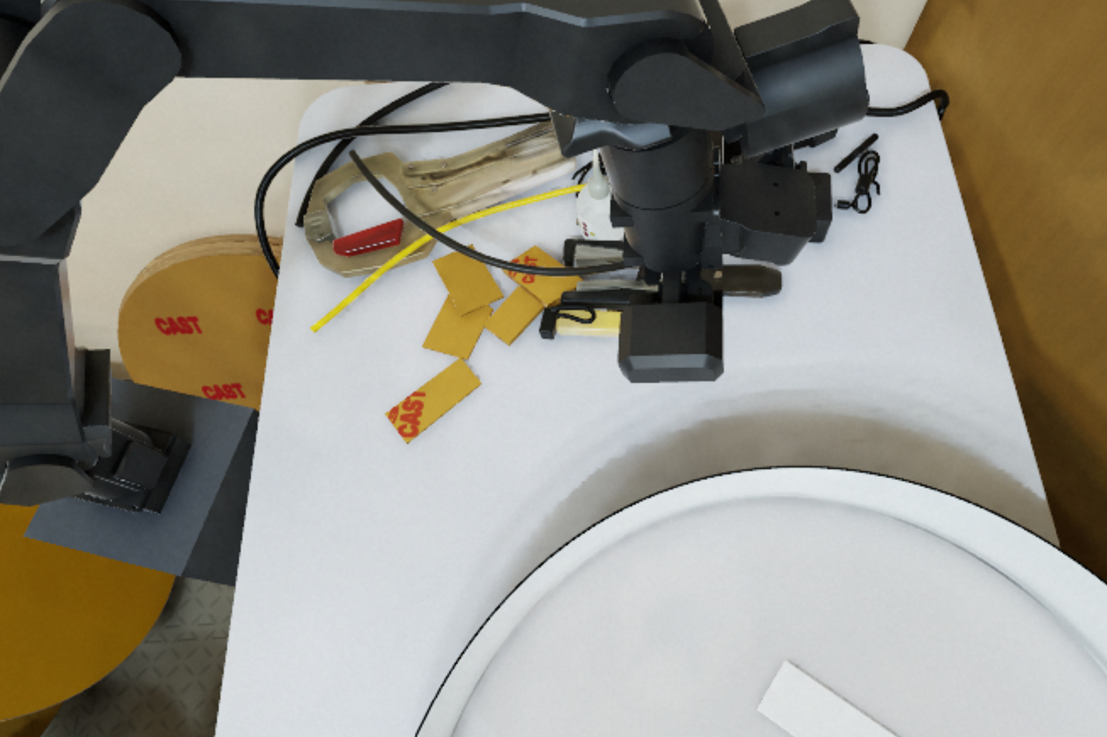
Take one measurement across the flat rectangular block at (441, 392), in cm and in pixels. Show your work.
Real span ≈ 7.6 cm
Edge pixels: (396, 428), (470, 369)
Span in the image = √((470 - 396)² + (428 - 369)²) = 95 px
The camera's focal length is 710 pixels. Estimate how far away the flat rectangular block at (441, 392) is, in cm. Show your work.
Depth = focal length · real span / span in the image = 710 · 7.6 / 95 = 56.8 cm
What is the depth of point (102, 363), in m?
0.458
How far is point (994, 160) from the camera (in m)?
0.636
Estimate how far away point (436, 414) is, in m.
0.580
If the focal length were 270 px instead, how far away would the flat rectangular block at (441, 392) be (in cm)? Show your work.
Depth = focal length · real span / span in the image = 270 · 7.6 / 95 = 21.6 cm
